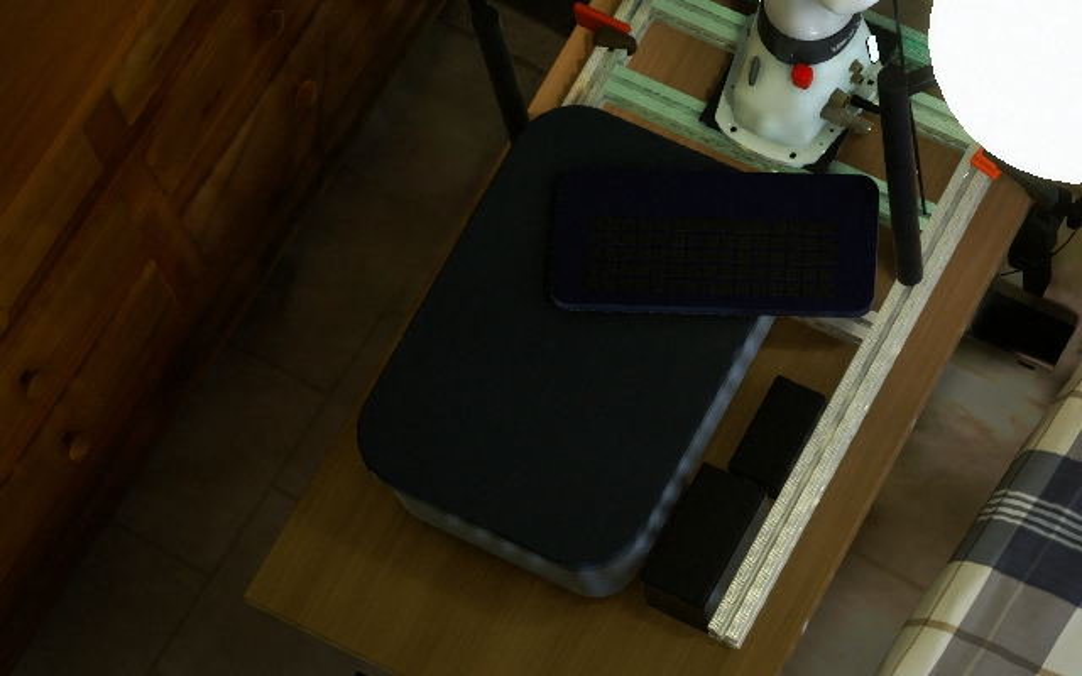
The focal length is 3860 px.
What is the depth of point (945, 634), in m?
4.429
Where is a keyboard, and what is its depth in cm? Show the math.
Position in the image: (622, 244)
Endpoints: (552, 237), (877, 247)
Size in the image = sqrt((877 - 552)^2 + (247 - 237)^2) = 325 px
Actual size ≈ 37.0 cm
Depth = focal length * actual size / size in the image = 3860 * 37.0 / 325 = 439.4 cm
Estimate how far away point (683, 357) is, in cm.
437.1
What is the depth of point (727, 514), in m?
4.389
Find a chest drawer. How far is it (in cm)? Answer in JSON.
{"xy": [54, 467], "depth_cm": 513.7}
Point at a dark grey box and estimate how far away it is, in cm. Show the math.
Position in the image: (499, 457)
Endpoints: (441, 269), (720, 420)
Size in the image = sqrt((720 - 441)^2 + (420 - 269)^2) = 317 px
Actual size ≈ 36.5 cm
Depth = focal length * actual size / size in the image = 3860 * 36.5 / 317 = 444.4 cm
